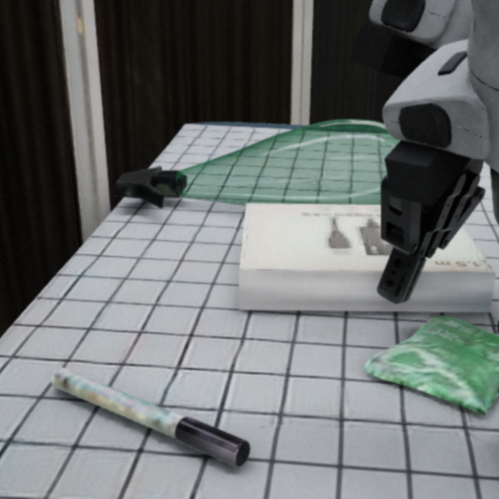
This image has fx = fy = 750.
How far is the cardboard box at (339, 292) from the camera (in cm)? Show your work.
True span ≈ 20.1 cm
Edge pixels: (239, 292), (492, 294)
Span in the image = sqrt((492 - 239)^2 + (294 - 292)^2) = 253 px
Distance from the camera = focal length * true span / span in the image = 750 * 20.1 / 253 = 59.6 cm
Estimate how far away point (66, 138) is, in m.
1.19
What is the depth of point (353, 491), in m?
0.41
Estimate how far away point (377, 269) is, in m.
0.59
